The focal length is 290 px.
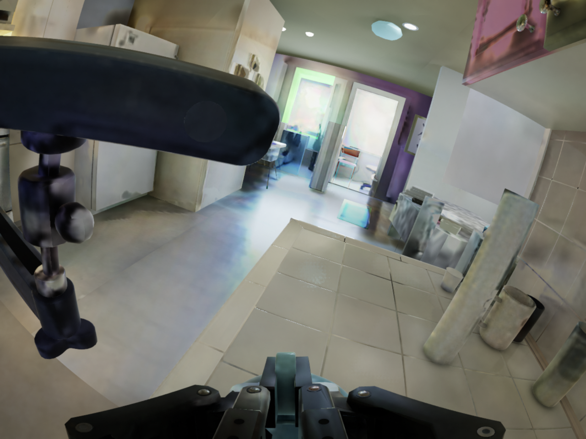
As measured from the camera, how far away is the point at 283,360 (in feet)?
0.406

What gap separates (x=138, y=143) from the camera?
0.088 m

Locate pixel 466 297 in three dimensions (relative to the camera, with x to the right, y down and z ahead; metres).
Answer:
(0.232, 0.104, 0.329)

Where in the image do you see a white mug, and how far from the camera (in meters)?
(503, 322), 0.399 meters

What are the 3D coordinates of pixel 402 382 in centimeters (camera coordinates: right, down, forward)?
(14.1, 21.1, 31.5)

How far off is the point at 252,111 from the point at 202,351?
11.28 inches

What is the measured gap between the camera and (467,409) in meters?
0.274

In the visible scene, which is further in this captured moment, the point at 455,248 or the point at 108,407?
the point at 455,248

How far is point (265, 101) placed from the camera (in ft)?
0.312

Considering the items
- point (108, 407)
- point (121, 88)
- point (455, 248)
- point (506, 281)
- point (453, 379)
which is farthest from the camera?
point (455, 248)

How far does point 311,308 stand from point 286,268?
114 millimetres

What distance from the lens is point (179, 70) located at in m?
0.079

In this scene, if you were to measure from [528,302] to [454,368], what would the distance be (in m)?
0.226

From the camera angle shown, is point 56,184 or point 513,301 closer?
point 56,184

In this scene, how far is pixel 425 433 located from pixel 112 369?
1.424m

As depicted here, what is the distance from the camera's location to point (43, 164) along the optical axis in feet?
0.267

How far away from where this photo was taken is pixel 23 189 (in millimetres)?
75

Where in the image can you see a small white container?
[453, 277]

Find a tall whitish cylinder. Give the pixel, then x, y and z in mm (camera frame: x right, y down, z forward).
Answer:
(447, 332), at (217, 159, 347)

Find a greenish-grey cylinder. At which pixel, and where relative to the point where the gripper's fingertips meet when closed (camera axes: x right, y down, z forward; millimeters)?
[558, 385], offset (416, 175, 119)

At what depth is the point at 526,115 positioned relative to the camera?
0.555 meters
